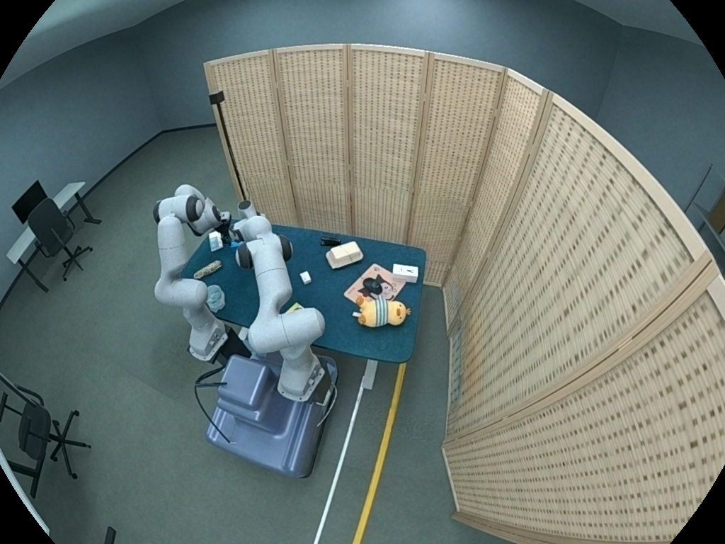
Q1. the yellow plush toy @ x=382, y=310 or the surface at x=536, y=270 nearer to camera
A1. surface at x=536, y=270

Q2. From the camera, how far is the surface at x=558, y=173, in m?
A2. 0.72

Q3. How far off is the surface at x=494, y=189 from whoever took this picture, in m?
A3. 1.28

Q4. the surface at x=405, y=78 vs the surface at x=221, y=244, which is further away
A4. surface at x=221, y=244

